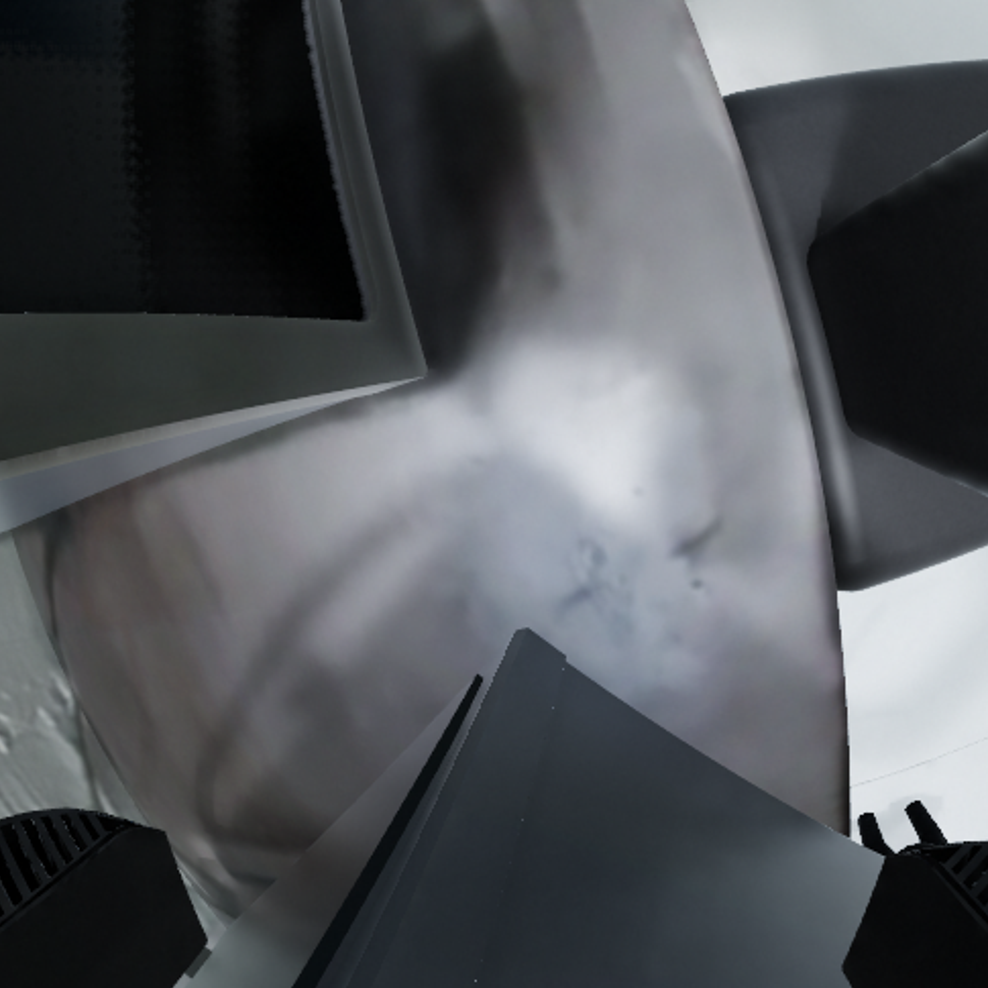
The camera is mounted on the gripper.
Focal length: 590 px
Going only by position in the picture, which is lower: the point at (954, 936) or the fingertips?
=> the point at (954, 936)
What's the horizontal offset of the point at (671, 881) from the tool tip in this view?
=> right 3.7 cm
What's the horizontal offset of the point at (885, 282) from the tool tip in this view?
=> right 18.7 cm
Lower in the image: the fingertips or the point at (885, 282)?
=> the fingertips
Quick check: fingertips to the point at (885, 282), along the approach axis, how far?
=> approx. 23.1 cm
